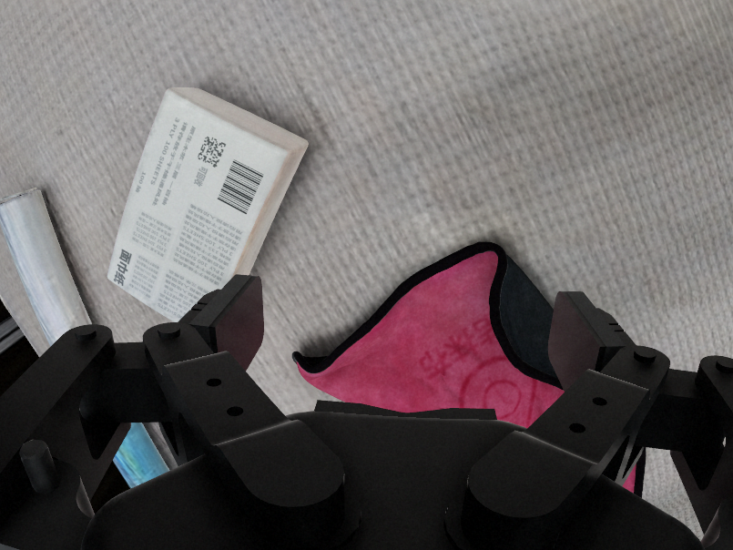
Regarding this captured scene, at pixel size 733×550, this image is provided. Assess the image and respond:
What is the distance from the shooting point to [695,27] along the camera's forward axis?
0.896 feet

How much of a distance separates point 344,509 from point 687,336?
0.39 m

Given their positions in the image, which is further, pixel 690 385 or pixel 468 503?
pixel 690 385

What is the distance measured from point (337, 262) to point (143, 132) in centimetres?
17.1

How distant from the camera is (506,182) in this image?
32.6cm

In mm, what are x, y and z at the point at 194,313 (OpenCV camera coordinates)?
(-44, 10, 125)

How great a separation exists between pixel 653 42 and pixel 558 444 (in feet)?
1.08

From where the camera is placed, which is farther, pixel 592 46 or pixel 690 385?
pixel 592 46

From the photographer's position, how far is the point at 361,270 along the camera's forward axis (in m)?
0.36

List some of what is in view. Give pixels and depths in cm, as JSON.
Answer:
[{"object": "tissue pack", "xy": [179, 190], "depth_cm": 28.9}]

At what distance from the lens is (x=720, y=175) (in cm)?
30.8

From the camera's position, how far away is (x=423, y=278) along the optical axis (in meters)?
0.35

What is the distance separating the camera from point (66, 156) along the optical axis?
13.60 inches

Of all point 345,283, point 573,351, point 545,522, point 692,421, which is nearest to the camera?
point 545,522

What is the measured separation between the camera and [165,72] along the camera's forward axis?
318 mm

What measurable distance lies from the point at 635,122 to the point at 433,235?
0.16m

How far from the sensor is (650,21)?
276 millimetres

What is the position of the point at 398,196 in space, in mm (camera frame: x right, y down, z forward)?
(21, -52, 335)
